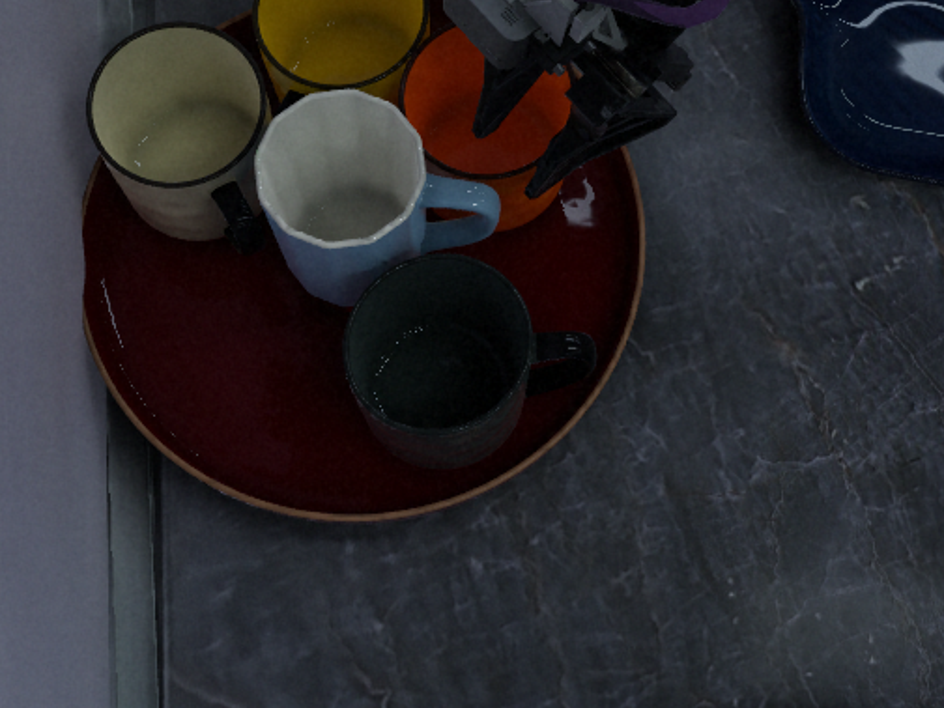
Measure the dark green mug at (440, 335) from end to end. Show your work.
Real size ≈ 10.5 cm
Edge pixels: (387, 269), (515, 427)
Size in the image = √((515 - 387)² + (427 - 269)²) = 203 px
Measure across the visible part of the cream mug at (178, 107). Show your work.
Real size ≈ 11.5 cm
Edge pixels: (171, 237), (184, 20)
Size in the image = √((184 - 171)² + (237 - 20)²) = 217 px
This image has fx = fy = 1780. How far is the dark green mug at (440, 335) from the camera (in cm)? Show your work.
Depth = focal length · real size / size in the image = 1780 · 10.5 / 203 = 92.1 cm
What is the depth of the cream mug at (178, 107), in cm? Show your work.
Depth = focal length · real size / size in the image = 1780 · 11.5 / 217 = 94.3 cm
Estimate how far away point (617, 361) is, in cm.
91.8
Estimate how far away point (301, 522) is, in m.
0.925
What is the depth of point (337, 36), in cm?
98.3
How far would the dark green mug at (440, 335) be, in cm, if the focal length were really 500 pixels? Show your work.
Depth = focal length · real size / size in the image = 500 · 10.5 / 203 = 25.9 cm
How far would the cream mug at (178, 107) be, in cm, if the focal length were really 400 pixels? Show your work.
Depth = focal length · real size / size in the image = 400 · 11.5 / 217 = 21.2 cm
